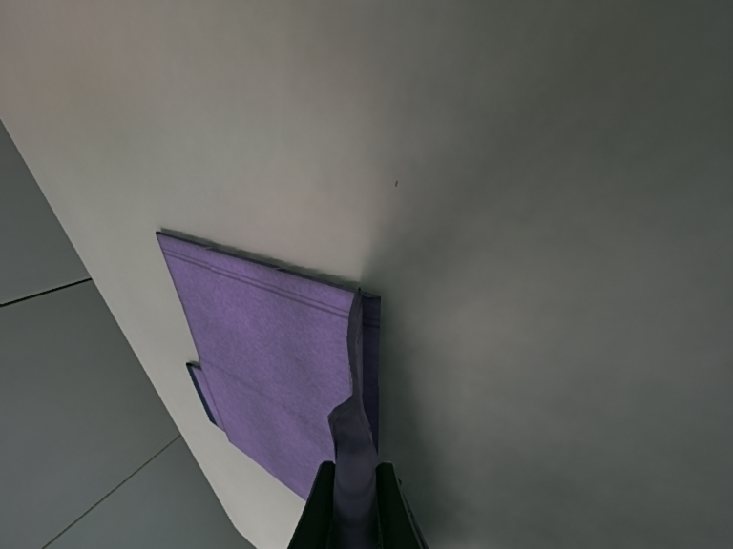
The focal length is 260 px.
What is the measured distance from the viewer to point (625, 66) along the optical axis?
0.068 meters

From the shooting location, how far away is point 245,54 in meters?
0.121

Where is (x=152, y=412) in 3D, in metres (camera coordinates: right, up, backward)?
(-0.474, -0.305, -0.576)

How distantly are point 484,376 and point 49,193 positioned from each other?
0.536 meters

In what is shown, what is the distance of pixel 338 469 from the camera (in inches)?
2.88

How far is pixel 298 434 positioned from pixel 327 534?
0.625ft

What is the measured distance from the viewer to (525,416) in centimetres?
12.3

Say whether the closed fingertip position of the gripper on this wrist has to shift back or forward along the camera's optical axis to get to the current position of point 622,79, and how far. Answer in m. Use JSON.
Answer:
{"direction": "back", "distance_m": 0.020}

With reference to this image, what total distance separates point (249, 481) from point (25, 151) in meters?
0.537

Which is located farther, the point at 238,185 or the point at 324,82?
the point at 238,185

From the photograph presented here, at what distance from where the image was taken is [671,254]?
0.255 feet

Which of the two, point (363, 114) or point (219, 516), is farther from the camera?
point (219, 516)

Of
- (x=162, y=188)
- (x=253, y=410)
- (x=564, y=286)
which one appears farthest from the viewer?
(x=253, y=410)

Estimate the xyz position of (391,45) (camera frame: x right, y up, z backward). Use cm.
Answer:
(0.9, 8.1, -9.2)

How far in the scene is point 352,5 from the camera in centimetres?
9.3

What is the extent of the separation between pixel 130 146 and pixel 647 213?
30.2 cm

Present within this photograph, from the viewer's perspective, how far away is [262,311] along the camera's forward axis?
0.620 ft

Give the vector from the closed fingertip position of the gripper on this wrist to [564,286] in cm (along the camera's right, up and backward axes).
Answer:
(7.5, 6.9, -0.6)

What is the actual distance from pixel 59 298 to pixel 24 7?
46.6 centimetres

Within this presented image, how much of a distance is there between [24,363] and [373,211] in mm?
675

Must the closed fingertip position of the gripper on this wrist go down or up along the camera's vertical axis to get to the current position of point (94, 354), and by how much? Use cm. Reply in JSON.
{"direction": "down", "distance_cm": 8.0}

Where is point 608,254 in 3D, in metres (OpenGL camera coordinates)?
(0.079, 0.007, -0.085)

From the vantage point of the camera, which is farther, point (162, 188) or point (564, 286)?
point (162, 188)

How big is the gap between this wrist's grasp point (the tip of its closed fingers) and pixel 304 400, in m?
0.131

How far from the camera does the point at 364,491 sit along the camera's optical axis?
0.070 m

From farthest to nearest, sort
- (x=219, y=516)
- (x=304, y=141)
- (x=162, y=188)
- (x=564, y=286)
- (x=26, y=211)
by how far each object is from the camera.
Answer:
1. (x=219, y=516)
2. (x=26, y=211)
3. (x=162, y=188)
4. (x=304, y=141)
5. (x=564, y=286)

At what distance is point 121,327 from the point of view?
1.380 ft
